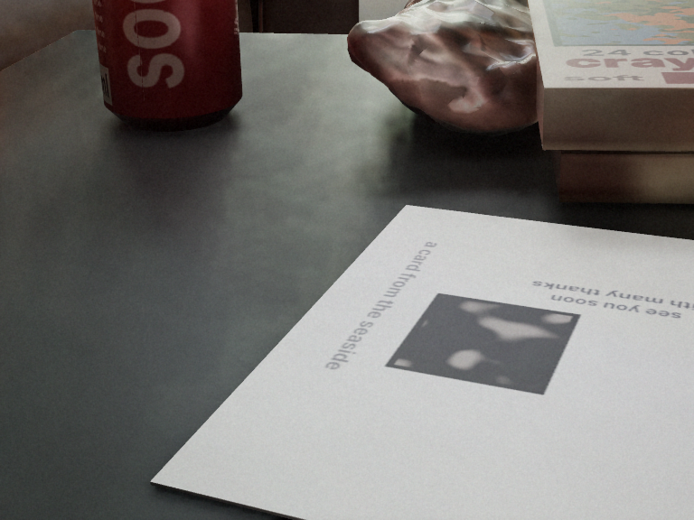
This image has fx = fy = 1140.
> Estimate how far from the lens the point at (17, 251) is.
about 409 mm
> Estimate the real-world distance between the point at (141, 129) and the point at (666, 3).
about 251 mm
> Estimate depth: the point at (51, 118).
about 556 mm
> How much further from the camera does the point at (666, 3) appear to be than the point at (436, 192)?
about 81 mm
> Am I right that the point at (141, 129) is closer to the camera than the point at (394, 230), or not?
nope
